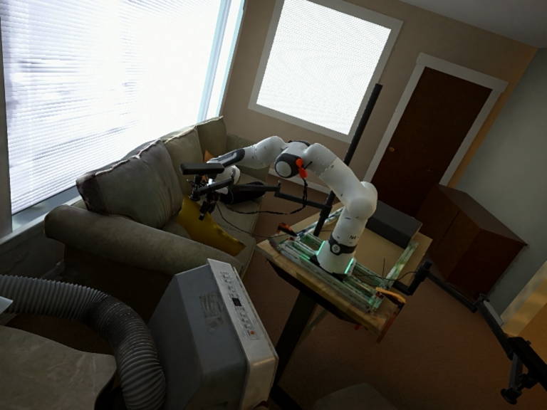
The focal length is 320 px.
Question: Find the distance between the spot at (164, 374) and the exhaust hose located at (110, 319). (Unit: centimeters) Round it.
Answer: 29 centimeters

Question: Which lies at a shorter distance from the camera: the sofa back cushion located at (131, 184) or the exhaust hose located at (110, 319)?
Answer: the exhaust hose

Question: How far off is the spot at (431, 379) from whoever took this picture? (Unit: centimeters) Round it.
Answer: 219 centimeters

Question: Which one is closer to the lens, the spot at (74, 258) or the spot at (164, 374), in this image?
Answer: the spot at (164, 374)

